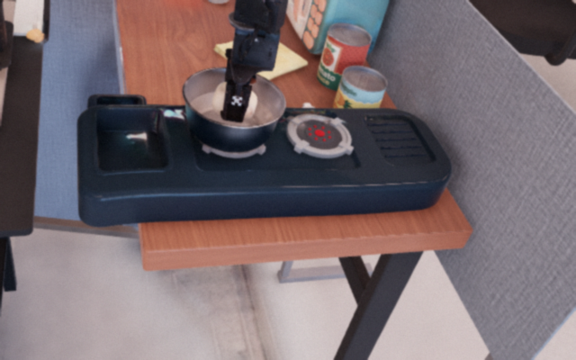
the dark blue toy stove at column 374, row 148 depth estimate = 0.755 m
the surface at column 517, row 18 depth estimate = 1.912 m
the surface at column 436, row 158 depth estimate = 0.764 m
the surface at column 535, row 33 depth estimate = 1.848 m
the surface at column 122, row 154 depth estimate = 0.701 m
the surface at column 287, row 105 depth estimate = 0.867 m
